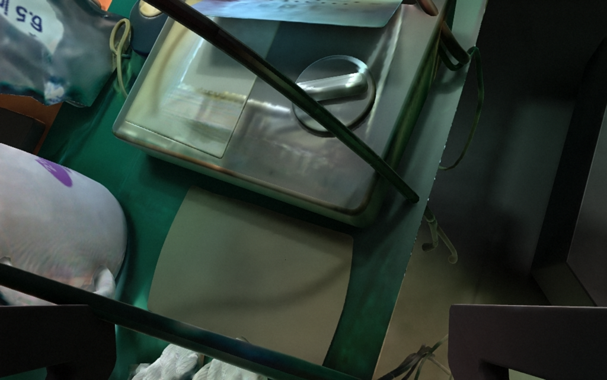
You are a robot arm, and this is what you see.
remaining stroke from the gripper tips to pixel 331,65 (cm): 9.0
offset from gripper axis to pixel 20,202 (cm; use signs: + is right and up): [-11.2, 2.2]
gap fingertips pixel 51,246 (cm): 13.3
forward distance from the gripper tips along the tool axis to pixel 20,202 (cm): 7.1
fingertip-to-pixel 331,65 lateral offset (cm; positive means right): 1.7
